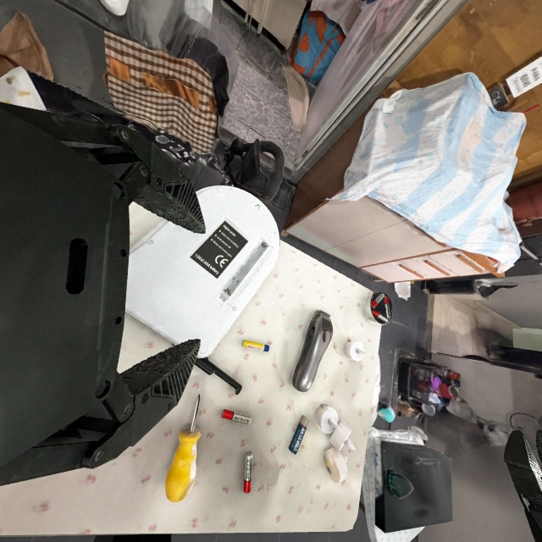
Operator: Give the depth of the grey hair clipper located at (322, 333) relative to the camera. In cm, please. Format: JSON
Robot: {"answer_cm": 31.7}
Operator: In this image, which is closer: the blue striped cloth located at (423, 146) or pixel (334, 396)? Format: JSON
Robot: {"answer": "pixel (334, 396)"}
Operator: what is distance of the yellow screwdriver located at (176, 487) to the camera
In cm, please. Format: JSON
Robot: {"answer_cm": 21.1}
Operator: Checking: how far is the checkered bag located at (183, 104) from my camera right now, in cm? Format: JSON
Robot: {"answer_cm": 76.9}
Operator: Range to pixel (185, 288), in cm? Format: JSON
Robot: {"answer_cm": 24.2}
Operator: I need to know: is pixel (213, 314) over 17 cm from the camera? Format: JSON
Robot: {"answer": true}
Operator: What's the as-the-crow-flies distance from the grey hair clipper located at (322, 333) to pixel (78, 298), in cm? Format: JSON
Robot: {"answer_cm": 31.0}
